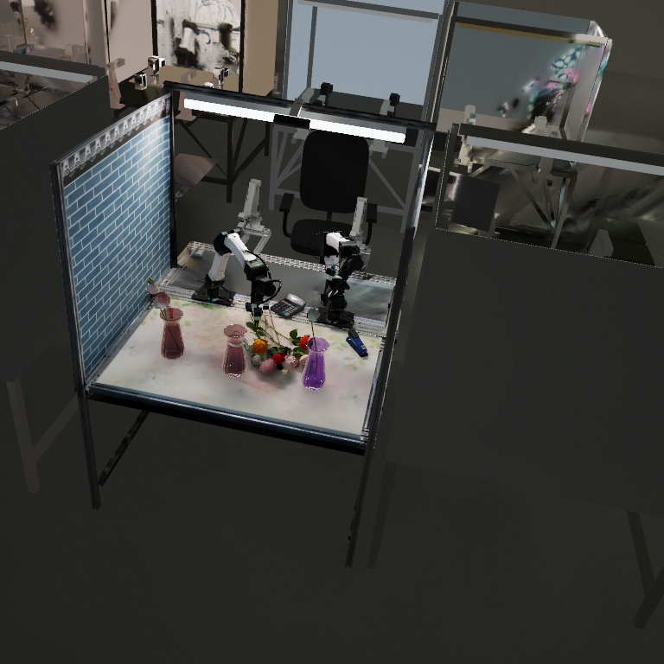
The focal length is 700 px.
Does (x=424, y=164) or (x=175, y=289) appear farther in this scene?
(x=175, y=289)

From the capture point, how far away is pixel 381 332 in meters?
3.38

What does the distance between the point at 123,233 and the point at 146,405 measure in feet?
2.46

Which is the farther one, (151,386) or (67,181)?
(151,386)

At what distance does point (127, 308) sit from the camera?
3.22m

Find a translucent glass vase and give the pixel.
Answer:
[175,346]

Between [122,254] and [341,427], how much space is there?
48.19 inches

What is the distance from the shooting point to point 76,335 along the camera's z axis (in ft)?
8.88

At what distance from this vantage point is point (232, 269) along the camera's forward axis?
373.3cm

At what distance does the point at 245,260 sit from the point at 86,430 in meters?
1.00

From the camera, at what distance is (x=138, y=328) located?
3.20 meters

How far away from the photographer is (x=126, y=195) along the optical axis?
296.4 centimetres

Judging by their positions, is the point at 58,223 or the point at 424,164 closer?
the point at 58,223

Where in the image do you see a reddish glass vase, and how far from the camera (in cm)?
[231,355], 291.1 cm

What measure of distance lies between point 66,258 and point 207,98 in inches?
43.36

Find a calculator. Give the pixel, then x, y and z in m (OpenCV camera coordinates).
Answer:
[288, 311], at (-0.214, -0.100, 3.409)

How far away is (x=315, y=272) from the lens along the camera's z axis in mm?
3794

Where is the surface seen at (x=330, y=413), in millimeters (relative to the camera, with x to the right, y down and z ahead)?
(-5, 334, 2843)

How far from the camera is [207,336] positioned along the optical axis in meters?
3.20

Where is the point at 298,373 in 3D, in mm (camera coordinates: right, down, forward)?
(-146, 180, 3046)
